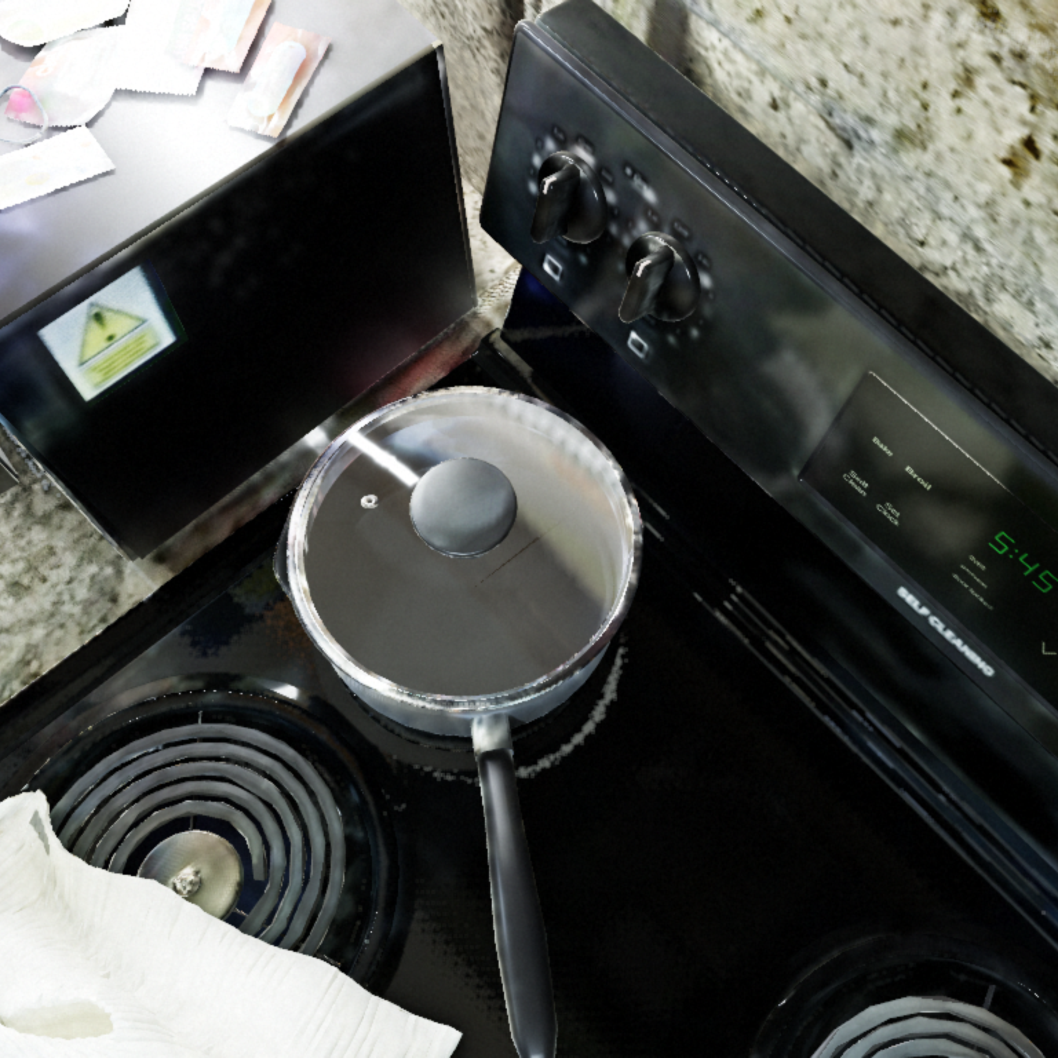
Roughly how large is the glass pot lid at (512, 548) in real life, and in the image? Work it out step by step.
Actual size ≈ 20.6 cm
Edges: (286, 548), (642, 548)
Apparent size = 642 − 286 = 356 px
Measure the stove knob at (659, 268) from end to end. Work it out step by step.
Actual size ≈ 4.7 cm
Edges: (659, 233), (659, 319)
Apparent size = 319 − 233 = 86 px
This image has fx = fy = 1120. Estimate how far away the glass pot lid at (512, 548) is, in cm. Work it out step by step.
Distance from the camera = focal length × actual size / apparent size = 1120 × 20.6 / 356 = 64.8 cm
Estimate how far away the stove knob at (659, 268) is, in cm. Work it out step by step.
Distance from the camera = focal length × actual size / apparent size = 1120 × 4.7 / 86 = 61.2 cm
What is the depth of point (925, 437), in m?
0.535
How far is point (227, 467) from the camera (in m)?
0.773
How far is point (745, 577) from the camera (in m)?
0.751
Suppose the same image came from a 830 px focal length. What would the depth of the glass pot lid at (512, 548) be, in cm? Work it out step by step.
Distance from the camera = focal length × actual size / apparent size = 830 × 20.6 / 356 = 48.0 cm
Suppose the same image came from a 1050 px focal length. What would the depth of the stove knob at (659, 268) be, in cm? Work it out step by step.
Distance from the camera = focal length × actual size / apparent size = 1050 × 4.7 / 86 = 57.4 cm
